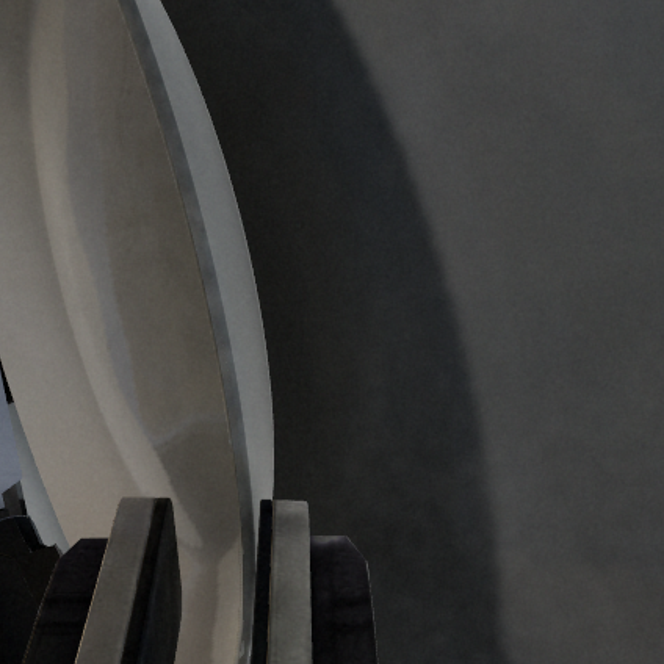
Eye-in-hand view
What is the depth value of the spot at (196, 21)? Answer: The spot at (196, 21) appears at a camera distance of 5.4 inches.
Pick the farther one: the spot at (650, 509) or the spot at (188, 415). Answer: Between the spot at (650, 509) and the spot at (188, 415), the greater distance from the camera belongs to the spot at (188, 415).
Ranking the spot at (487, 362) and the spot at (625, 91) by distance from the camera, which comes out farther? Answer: From the camera's viewpoint, the farther of the spot at (487, 362) and the spot at (625, 91) is the spot at (487, 362).
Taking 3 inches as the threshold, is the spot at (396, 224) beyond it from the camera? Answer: yes
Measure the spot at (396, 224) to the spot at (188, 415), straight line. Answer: The segment joining the spot at (396, 224) and the spot at (188, 415) has a length of 3.3 inches.
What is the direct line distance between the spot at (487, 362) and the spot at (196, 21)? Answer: A straight line from the spot at (487, 362) to the spot at (196, 21) would be 3.0 inches long.
